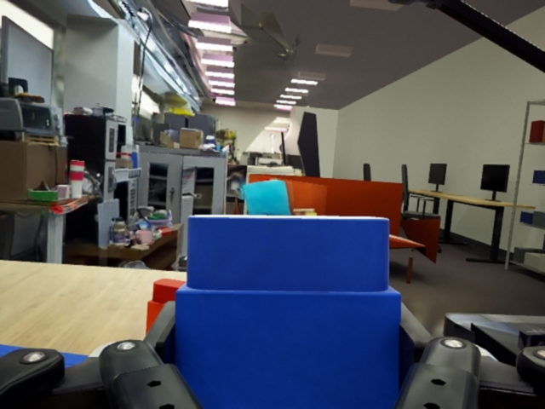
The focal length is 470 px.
Input: From this vantage point, how far off is the spot at 201,344 in centimetres?
Output: 12.9cm.
Input: which of the spot at 307,235 and the spot at 469,406 does the camera see from farther away
Output: The spot at 307,235.
Input: Check whether the distance from the camera to the spot at 391,346 is below 20cm. Reply YES or NO.
Output: YES.
